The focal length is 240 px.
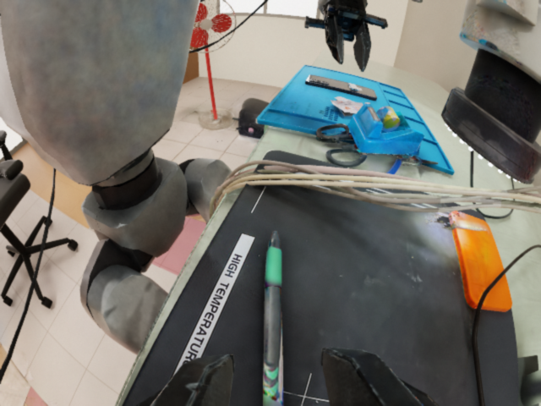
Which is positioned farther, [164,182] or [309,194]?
[164,182]

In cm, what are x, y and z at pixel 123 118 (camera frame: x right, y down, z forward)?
(-11.4, -6.5, 15.1)

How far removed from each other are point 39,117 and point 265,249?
0.17 metres

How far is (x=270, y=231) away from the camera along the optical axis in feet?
0.51

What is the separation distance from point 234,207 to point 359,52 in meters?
0.23

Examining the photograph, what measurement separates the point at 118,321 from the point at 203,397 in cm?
24.1

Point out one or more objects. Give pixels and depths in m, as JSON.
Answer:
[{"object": "black office chair", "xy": [12, 176], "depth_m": 0.536}, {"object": "smartphone", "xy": [326, 82], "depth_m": 0.461}, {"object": "standing fan", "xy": [222, 26], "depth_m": 1.190}, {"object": "blue tape dispenser", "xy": [370, 134], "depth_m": 0.238}]

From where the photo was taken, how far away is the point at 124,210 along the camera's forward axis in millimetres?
229

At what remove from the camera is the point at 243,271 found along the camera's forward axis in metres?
0.13

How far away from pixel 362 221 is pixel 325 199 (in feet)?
0.11

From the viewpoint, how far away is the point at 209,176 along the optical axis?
14.02 inches

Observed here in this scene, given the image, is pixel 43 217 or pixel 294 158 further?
pixel 43 217

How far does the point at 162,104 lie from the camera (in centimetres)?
19.4

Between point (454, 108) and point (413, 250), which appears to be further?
point (413, 250)

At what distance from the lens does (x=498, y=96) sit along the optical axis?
0.07 m

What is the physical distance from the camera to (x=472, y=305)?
11.3 cm

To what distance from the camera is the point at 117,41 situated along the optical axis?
10.3cm

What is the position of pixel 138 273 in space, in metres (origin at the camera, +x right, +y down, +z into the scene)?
(-0.157, 0.084, 0.241)
